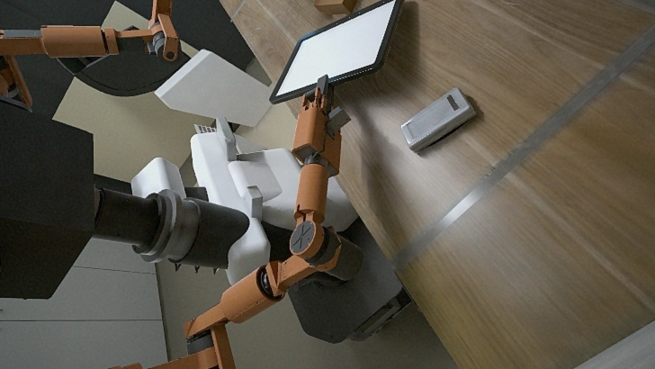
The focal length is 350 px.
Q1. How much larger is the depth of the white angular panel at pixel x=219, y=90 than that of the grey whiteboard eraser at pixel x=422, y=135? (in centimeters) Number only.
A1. 162.8

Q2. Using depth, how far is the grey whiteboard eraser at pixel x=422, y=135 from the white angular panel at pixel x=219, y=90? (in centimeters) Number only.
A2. 189.5

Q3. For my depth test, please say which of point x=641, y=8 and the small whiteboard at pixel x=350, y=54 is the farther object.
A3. small whiteboard at pixel x=350, y=54

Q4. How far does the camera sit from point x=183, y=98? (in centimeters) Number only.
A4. 212.5

